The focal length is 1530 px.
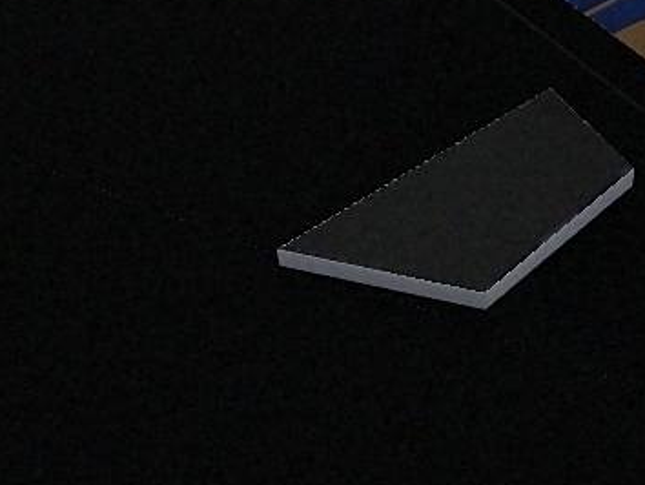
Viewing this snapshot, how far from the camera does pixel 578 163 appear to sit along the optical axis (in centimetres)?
33.9

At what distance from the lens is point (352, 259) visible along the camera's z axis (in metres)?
0.331

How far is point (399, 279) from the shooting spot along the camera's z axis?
0.330m

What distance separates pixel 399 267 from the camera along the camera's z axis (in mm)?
329

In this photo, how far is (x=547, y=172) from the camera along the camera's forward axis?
339 millimetres

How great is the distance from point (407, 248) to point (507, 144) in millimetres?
35

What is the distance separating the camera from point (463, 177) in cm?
34.0

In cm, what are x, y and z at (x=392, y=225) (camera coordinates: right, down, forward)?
(1.5, -0.4, 33.5)

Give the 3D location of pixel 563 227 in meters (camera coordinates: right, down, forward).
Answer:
(0.052, -0.003, 0.331)

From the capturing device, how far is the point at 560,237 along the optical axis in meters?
0.333

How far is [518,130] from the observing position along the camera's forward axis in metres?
0.346
